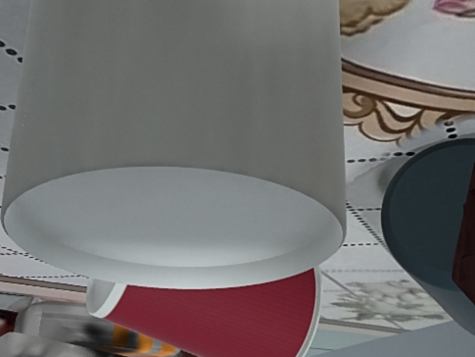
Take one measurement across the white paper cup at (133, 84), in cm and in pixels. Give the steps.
Physical size ≈ 4.7 cm
Edge pixels: (18, 84), (341, 84)
Apparent size = 341 - 18 = 323 px
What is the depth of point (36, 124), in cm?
6.4
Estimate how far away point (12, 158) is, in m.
0.068
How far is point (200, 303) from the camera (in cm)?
24.1
